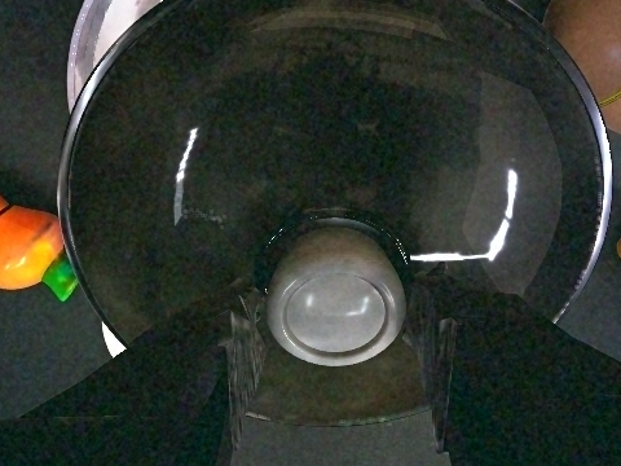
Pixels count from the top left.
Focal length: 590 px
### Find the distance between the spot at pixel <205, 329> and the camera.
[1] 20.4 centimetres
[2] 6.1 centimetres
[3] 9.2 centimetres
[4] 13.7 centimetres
3

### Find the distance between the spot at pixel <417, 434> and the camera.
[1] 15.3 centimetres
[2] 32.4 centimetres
2

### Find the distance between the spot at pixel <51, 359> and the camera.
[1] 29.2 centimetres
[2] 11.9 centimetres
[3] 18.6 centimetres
1

